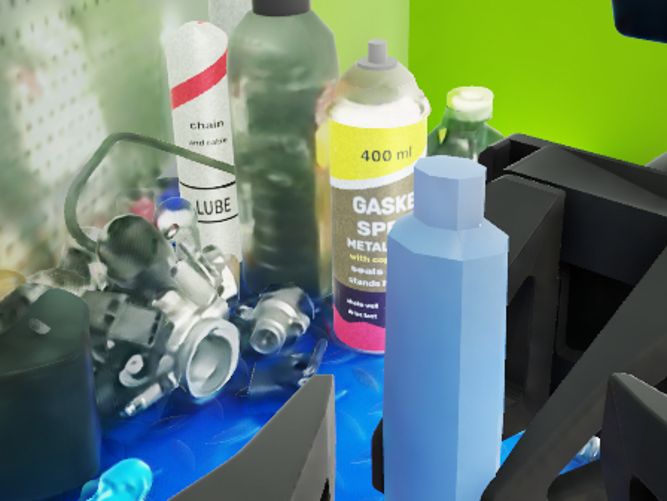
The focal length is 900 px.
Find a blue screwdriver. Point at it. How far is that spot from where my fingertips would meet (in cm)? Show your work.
Where the fingertips would meet: pixel (468, 411), depth ≈ 12.8 cm
Blue screwdriver: pixel (463, 328), depth ≈ 14.6 cm
Forward = object depth - fingertip depth = 14.6 - 12.8 = 1.8 cm
Right of the fingertips ≈ 0.1 cm
Down from the fingertips ≈ -0.9 cm
Distance = √(forward² + right² + down²) = √(1.8² + 0.1² + (-0.9)²) = 2.0 cm
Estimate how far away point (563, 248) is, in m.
0.222
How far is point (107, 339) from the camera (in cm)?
48.5
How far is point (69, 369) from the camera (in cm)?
45.5
